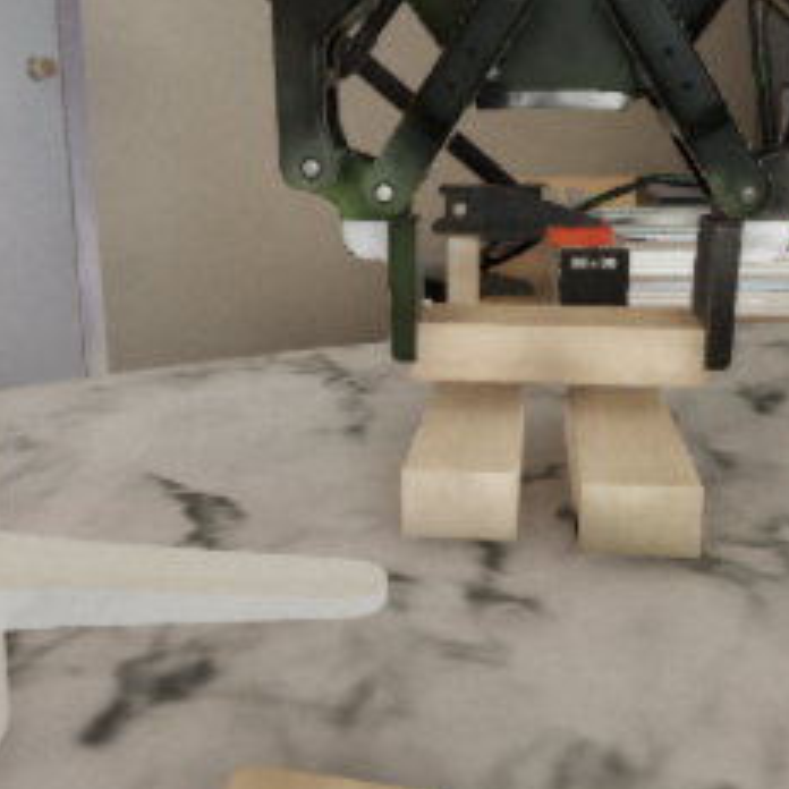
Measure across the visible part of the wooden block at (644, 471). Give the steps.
Actual span ~ 2.6 cm
Opposite edges: (567, 471), (693, 471)
Apparent span = 693 - 567 = 126 px
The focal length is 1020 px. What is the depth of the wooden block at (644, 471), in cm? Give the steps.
Depth = focal length * actual span / apparent span = 1020 * 2.6 / 126 = 21.0 cm
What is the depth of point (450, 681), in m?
0.166
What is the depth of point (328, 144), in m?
0.249
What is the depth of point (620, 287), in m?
0.560
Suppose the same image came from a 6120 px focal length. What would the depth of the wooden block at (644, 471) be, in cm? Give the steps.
Depth = focal length * actual span / apparent span = 6120 * 2.6 / 126 = 126.3 cm
